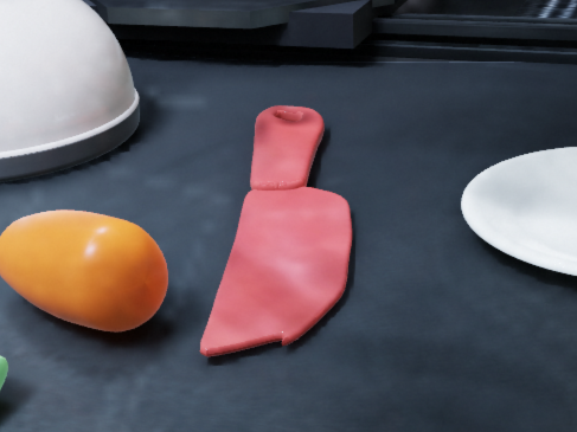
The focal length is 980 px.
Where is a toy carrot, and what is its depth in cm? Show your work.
Pixel: (59, 273)
Edges: (67, 321), (95, 213)
Size in pixels = √((95 − 67)² + (321 − 213)²) = 112 px
True size ≈ 3.2 cm
Distance = focal length × true size ÷ size in pixels = 980 × 3.2 ÷ 112 = 28.0 cm
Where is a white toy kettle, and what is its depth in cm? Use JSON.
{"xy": [8, 104], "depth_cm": 38.8}
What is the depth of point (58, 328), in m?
0.29
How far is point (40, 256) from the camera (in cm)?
27.6
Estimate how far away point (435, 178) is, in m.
0.38
